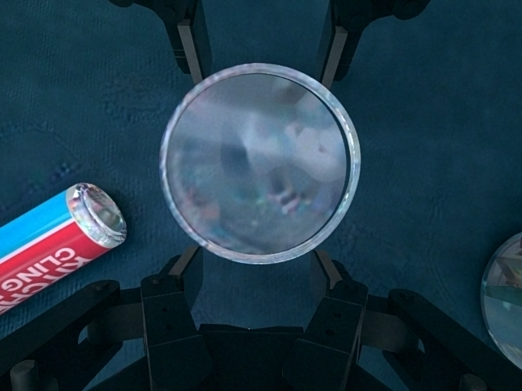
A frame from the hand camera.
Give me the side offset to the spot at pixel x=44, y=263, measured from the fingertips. 12.0 cm left
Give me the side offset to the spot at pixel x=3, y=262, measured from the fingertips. 13.9 cm left
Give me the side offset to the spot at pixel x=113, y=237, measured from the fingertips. 8.6 cm left
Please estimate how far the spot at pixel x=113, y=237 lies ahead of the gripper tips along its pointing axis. 2.4 cm
